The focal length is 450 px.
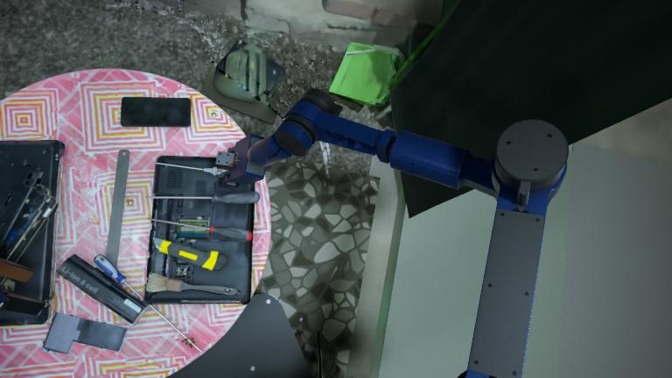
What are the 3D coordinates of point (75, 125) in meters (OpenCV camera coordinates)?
(-0.612, -0.149, 1.051)

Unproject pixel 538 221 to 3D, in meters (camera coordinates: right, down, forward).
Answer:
(0.227, 0.037, 0.500)

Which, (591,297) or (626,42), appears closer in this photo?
(626,42)

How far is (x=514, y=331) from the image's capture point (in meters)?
0.474

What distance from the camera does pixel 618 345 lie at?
1.707 m

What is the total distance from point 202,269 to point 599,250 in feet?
5.113

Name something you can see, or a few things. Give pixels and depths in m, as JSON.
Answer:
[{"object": "black phone", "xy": [158, 112], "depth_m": 1.075}, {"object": "steel ruler", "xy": [125, 161], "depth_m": 1.048}, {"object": "black laptop battery", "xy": [106, 297], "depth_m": 0.964}, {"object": "green dustpan", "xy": [370, 85], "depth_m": 1.880}]

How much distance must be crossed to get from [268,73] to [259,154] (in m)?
1.061

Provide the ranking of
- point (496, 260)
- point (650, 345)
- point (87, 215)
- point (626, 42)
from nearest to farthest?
point (496, 260) < point (626, 42) < point (87, 215) < point (650, 345)

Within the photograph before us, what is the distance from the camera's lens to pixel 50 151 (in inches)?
39.52

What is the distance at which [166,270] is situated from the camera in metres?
0.999

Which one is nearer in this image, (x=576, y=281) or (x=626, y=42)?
(x=626, y=42)

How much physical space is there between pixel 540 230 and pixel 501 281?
0.071 meters

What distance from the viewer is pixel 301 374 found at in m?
1.295

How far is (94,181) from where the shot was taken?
1031 mm

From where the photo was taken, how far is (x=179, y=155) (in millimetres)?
1071

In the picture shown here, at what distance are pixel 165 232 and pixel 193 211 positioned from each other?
0.079 m

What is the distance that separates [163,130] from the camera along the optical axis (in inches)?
42.41
